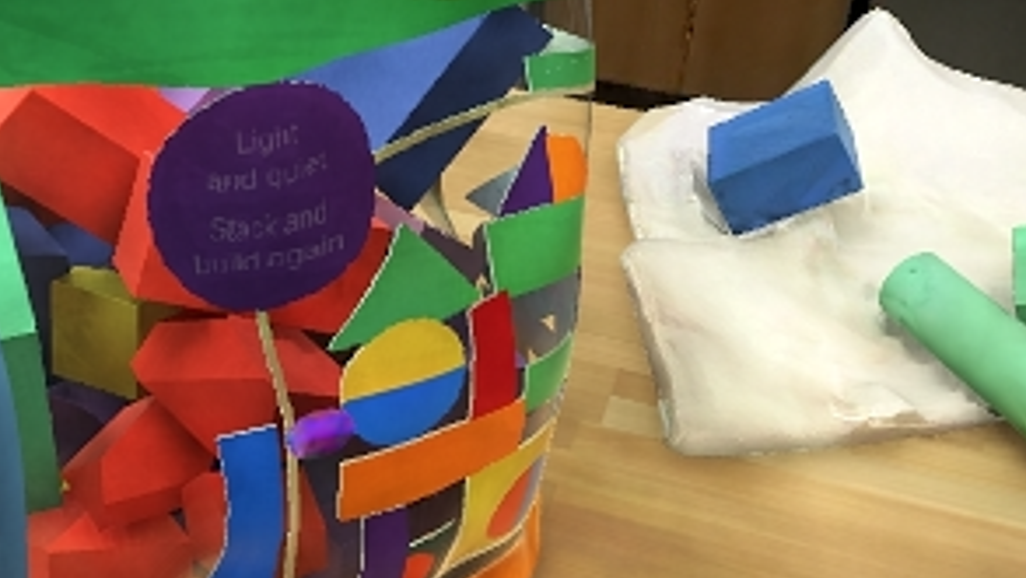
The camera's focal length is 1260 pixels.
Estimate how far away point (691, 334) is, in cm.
60.4
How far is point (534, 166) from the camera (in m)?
0.35
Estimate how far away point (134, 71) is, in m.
0.29
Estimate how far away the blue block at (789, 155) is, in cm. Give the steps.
Real span ≈ 8.4 cm
Opposite edges: (707, 186), (853, 131)
Span in the image = √((853 - 707)² + (186 - 131)²) = 156 px
Depth = focal length × real span / span in the image = 1260 × 8.4 / 156 = 67.8 cm
